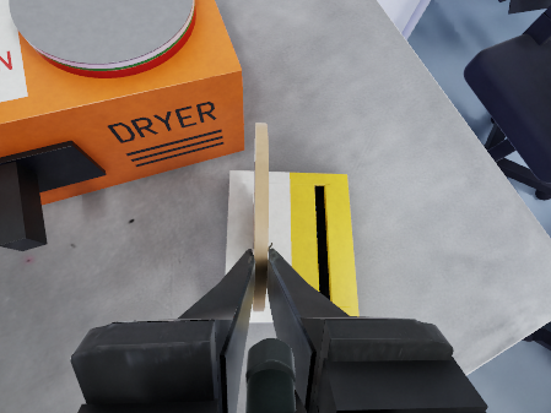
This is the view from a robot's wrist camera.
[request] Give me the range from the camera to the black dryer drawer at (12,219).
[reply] 17.8 cm
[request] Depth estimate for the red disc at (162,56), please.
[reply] 18.6 cm
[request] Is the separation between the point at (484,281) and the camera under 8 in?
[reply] no
